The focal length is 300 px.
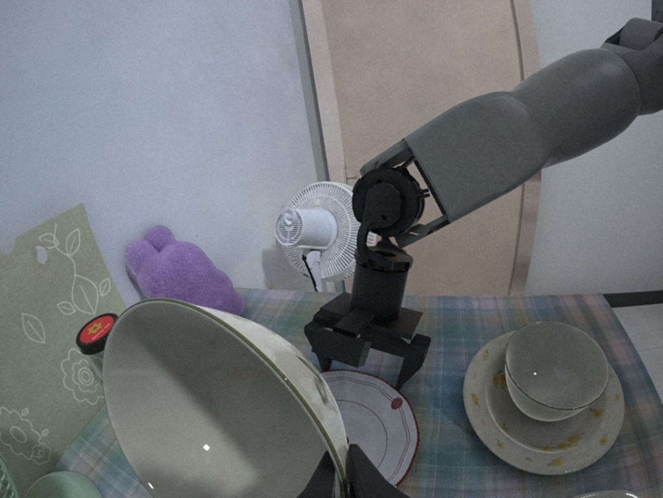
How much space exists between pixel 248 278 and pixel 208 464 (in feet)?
2.347

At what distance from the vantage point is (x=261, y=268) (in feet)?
2.958

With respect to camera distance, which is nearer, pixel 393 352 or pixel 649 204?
pixel 393 352

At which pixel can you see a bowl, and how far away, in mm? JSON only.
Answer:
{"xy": [566, 356], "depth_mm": 272}

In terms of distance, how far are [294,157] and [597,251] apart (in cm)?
156.9

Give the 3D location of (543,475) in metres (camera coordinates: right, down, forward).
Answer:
(0.219, 0.234, 0.189)

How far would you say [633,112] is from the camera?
0.171m

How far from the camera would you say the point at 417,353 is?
27.6 centimetres

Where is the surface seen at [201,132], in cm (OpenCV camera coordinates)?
(-30.4, -27.2, 61.8)

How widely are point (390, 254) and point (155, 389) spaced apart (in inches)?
10.11

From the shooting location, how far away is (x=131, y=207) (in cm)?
44.6

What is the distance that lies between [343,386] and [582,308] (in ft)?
1.405

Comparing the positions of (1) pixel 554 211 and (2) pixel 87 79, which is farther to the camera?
(1) pixel 554 211

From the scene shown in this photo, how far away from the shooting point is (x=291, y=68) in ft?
3.538

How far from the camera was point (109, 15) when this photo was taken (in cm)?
31.1

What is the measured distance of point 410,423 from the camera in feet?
0.875

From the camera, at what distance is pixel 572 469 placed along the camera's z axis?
0.524ft

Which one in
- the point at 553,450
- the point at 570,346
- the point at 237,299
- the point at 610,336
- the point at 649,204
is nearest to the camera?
the point at 553,450
